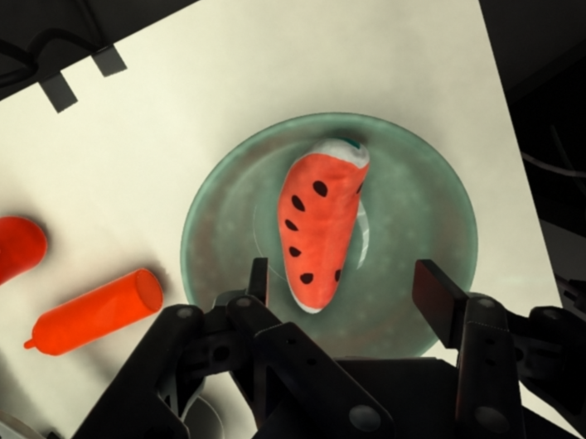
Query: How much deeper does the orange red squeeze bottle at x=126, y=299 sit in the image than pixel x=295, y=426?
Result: 182 mm
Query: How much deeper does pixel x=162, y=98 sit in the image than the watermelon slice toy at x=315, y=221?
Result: 33 mm
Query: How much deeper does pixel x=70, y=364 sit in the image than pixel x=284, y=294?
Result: 42 mm
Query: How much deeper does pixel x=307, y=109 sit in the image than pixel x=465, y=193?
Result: 67 mm
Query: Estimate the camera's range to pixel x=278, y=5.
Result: 235 mm
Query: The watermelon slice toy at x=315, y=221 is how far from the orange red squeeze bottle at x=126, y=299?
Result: 153 mm
